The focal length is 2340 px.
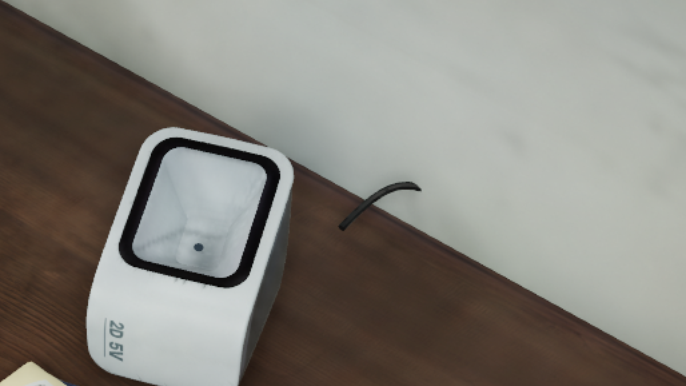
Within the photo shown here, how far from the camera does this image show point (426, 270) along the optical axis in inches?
52.88

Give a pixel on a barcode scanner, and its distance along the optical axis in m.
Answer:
(160, 315), 1.228 m

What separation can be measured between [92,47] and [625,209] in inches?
15.34

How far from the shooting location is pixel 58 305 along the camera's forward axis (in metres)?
1.300

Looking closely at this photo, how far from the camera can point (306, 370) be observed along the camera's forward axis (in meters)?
1.276

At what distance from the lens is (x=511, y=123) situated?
1.277 meters

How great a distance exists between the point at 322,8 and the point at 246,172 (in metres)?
0.114

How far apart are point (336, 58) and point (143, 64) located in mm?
165

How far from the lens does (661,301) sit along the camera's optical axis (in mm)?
1276

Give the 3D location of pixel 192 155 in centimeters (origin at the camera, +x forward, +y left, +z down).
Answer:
(127.6, 8.2, -2.0)

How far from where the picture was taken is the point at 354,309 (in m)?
1.315

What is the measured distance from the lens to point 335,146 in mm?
1377

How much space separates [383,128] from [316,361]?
147 millimetres

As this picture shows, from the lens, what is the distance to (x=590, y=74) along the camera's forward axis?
4.012 feet

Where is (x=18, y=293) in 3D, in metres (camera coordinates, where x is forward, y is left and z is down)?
(1.305, 0.182, 0.056)
